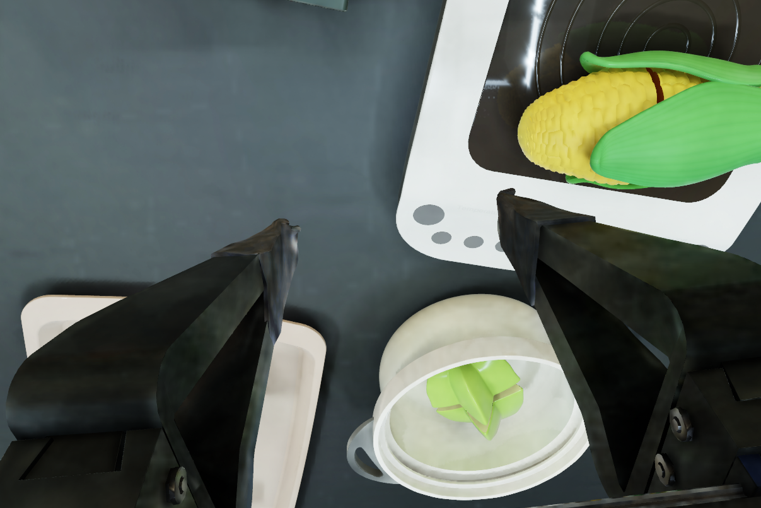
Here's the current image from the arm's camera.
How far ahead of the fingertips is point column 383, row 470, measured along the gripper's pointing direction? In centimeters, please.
3.5

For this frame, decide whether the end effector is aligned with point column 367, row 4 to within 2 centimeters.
No

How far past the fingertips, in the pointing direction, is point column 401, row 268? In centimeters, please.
9.0

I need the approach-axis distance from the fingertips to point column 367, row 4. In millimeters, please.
97

